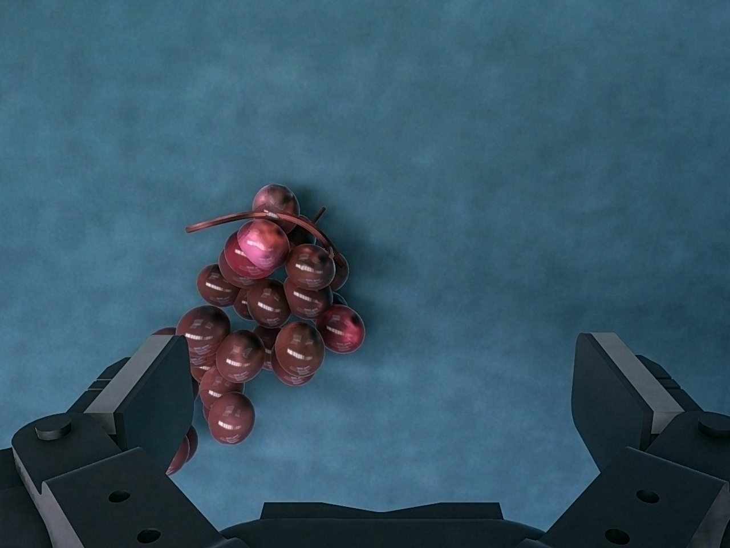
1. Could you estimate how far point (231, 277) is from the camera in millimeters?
It's roughly 266 mm from the lens.
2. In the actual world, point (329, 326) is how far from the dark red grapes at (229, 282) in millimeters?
roughly 47 mm
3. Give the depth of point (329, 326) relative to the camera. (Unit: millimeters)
The depth is 267 mm.
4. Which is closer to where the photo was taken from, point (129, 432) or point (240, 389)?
Point (129, 432) is nearer the lens.
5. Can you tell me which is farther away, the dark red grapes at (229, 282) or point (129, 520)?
It's the dark red grapes at (229, 282).
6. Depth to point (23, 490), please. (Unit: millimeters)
The depth is 97 mm.
